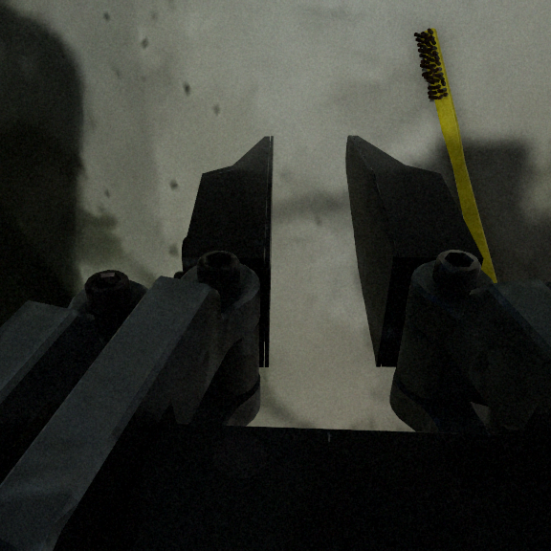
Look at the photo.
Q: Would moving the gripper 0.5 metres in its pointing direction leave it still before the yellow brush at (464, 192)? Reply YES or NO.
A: NO.
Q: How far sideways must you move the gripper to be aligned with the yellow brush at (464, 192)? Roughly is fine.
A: 0.11 metres right.
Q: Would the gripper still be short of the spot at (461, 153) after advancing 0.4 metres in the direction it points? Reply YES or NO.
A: NO.
